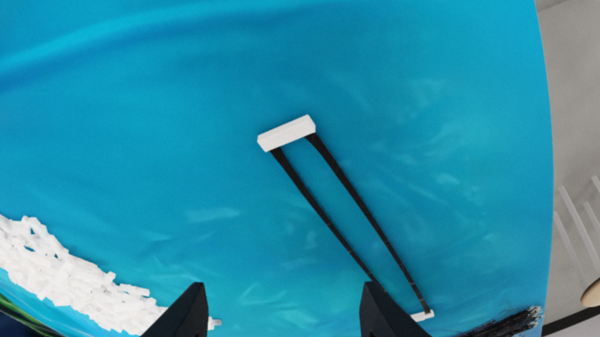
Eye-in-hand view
How far does the point at (98, 298) sit to either side of the jaws? left by 17.5 cm
What forward advance puts the fingertips level with the black cable harness seen at (280, 159)? 10.3 cm
Suppose you drive the end effector forward by 6 cm. Would you still come up short of the point at (98, 298)? Answer yes or no. yes
